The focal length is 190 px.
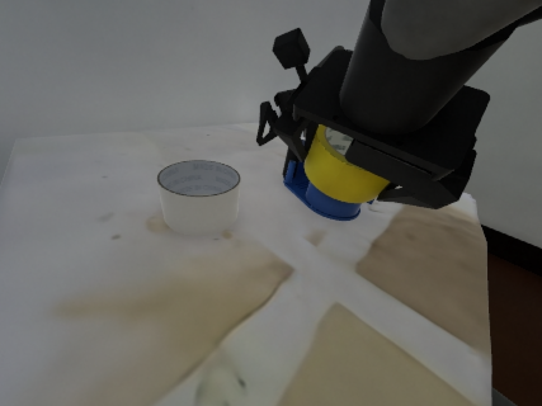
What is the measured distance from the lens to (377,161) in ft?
0.438

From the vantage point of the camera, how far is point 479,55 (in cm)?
8.2

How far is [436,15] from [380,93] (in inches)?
1.34

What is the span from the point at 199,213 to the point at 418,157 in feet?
0.522

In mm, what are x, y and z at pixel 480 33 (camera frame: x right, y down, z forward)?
(67, -55, 69)

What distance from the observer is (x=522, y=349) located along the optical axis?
27.38 inches

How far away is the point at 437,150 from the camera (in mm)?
116

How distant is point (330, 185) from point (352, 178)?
24mm

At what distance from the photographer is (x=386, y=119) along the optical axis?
0.112 meters

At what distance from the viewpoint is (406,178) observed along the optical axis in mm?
133

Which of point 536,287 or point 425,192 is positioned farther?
point 536,287

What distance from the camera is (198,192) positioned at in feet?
0.781

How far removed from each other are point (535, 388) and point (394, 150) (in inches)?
38.85

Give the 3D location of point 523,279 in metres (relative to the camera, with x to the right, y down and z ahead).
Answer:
(1.149, 0.361, 0.993)

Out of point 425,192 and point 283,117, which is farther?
point 283,117

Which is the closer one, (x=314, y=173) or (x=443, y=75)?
(x=443, y=75)

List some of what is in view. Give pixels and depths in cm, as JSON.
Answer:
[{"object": "white tape ring", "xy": [189, 216], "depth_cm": 16.5}]

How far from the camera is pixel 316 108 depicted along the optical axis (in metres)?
0.131
